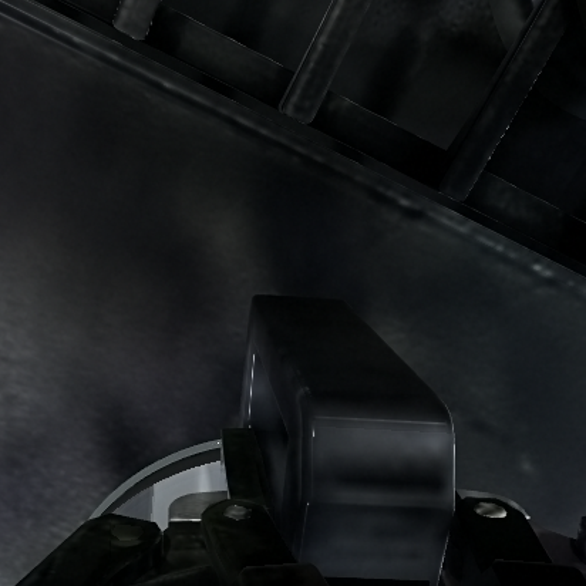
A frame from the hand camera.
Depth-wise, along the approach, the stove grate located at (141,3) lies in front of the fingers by 8.7 centimeters.
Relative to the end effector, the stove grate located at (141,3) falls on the left.
